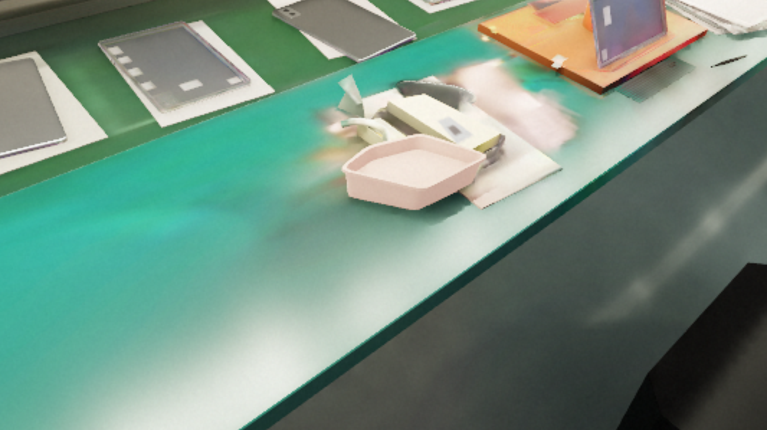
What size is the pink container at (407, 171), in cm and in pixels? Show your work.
Physical size: about 20.2 cm
Opposite edges: (347, 188), (486, 155)
Apparent size = sqrt((486 - 347)^2 + (188 - 155)^2) = 143 px
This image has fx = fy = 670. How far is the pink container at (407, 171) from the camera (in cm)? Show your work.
Depth = focal length * physical size / apparent size = 670 * 20.2 / 143 = 94.6 cm
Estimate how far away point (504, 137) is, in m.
1.036
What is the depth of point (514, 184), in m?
0.971
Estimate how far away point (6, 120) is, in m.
1.001
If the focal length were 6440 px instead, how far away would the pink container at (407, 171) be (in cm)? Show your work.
Depth = focal length * physical size / apparent size = 6440 * 20.2 / 143 = 909.7 cm
